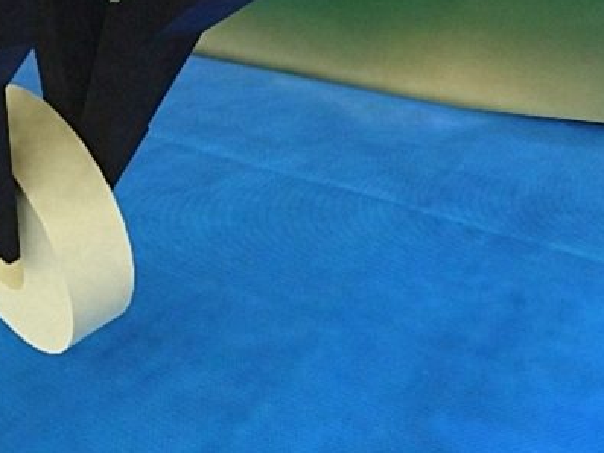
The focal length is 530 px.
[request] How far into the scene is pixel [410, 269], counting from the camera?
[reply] 24.0 centimetres.
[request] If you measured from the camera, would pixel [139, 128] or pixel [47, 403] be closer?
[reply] Pixel [139, 128].
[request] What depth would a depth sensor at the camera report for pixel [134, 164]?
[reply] 32.6 centimetres.
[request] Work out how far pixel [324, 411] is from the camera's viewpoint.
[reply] 17.3 centimetres.
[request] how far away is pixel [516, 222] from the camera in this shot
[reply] 27.6 centimetres.
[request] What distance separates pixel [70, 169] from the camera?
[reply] 12.0 centimetres.
